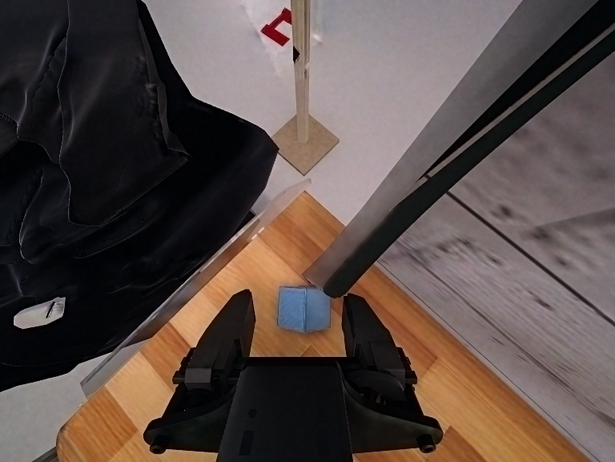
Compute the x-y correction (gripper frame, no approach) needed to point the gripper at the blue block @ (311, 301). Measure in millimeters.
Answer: 7 millimeters right, then 10 millimeters down
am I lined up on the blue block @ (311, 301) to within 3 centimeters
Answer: yes
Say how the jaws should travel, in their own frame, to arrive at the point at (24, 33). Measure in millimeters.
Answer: 290 millimeters left, then 194 millimeters up, then 191 millimeters forward
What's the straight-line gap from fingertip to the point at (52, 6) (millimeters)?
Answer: around 423 millimeters
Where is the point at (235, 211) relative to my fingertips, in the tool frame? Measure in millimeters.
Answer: 143 millimeters left, then 48 millimeters down, then 343 millimeters forward
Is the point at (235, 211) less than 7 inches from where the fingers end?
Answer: no
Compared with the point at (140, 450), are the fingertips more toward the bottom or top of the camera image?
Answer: top
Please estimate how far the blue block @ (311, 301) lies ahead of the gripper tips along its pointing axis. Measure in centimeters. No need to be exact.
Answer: around 2 centimeters
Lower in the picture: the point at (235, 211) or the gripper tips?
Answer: the gripper tips
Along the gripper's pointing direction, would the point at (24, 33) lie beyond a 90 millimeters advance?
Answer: yes
